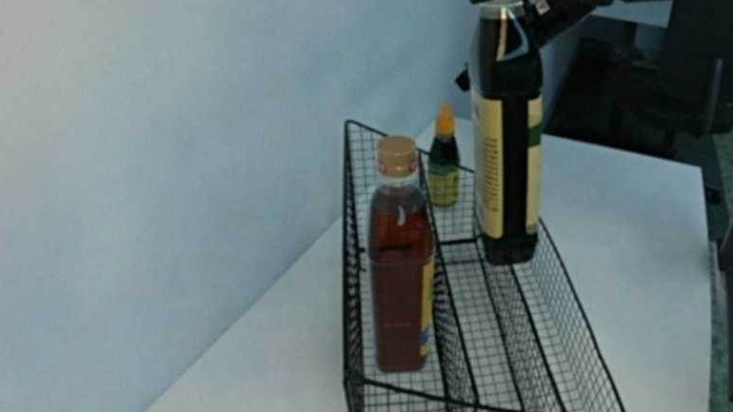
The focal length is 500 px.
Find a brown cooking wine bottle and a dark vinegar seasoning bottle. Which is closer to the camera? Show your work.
Brown cooking wine bottle: at (400, 253), depth: about 40.0 cm
Dark vinegar seasoning bottle: at (502, 32), depth: about 32.7 cm
Depths: 32.7 < 40.0
Answer: dark vinegar seasoning bottle
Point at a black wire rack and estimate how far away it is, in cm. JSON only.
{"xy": [351, 379], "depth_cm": 27.3}
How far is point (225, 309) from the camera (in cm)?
59.2
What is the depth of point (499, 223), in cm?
38.0
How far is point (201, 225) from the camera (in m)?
0.531
